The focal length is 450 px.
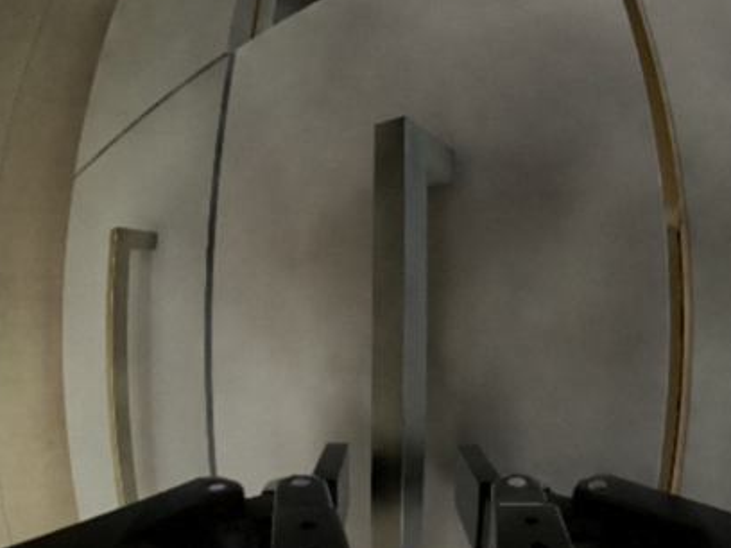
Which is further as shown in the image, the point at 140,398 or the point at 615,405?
the point at 140,398

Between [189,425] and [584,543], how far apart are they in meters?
0.23

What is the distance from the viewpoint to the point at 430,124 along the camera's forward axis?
0.525 feet

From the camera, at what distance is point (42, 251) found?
50.3 centimetres

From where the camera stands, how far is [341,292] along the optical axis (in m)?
0.18

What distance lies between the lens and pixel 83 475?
39.3cm

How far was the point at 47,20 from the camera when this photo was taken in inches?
19.16

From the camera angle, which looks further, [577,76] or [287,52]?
[287,52]

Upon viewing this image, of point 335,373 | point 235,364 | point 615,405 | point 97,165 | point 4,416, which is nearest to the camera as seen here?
point 615,405

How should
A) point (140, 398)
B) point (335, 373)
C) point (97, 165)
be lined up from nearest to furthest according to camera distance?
1. point (335, 373)
2. point (140, 398)
3. point (97, 165)

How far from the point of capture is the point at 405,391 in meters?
0.12

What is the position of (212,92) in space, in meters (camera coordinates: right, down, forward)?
(-0.100, -0.120, 0.265)

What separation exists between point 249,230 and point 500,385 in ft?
0.47

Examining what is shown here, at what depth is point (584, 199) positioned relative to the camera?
12.3cm

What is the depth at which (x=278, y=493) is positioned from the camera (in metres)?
0.08

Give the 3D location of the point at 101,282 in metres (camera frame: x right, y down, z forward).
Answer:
(-0.241, 0.003, 0.359)

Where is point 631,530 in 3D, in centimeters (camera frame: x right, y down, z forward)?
(5.9, 5.6, 7.4)

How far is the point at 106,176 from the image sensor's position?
14.95 inches

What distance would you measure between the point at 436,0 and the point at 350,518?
0.721 ft

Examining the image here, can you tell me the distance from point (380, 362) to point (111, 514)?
81 mm

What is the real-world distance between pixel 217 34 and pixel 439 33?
18.5 cm

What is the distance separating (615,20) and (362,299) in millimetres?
139

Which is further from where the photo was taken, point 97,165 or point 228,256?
point 97,165
